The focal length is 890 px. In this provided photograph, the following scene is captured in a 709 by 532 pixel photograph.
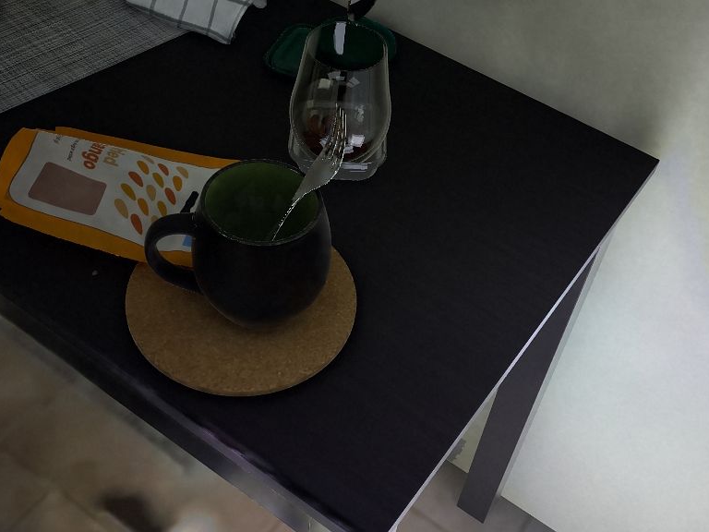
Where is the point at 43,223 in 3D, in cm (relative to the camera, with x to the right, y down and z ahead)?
(-25.2, -3.4, 72.7)

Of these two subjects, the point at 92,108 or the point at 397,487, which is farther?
the point at 92,108

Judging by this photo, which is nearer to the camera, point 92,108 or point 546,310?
point 546,310

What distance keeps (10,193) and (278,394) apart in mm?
276

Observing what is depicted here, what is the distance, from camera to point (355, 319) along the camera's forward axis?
0.722 m

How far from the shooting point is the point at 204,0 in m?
0.939

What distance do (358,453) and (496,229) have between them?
0.261m

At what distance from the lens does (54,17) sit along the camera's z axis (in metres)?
0.949

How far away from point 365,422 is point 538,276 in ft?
0.701

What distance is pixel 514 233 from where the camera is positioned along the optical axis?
0.799 meters

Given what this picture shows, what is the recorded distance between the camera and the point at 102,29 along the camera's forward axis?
3.092 feet

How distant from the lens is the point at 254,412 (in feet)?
2.161

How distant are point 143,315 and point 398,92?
14.67 inches

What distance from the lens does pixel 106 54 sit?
3.004 ft

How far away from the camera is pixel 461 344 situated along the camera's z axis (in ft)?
2.342

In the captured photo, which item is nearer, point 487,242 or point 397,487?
point 397,487

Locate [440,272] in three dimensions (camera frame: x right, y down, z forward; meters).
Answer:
(0.074, 0.005, 0.762)
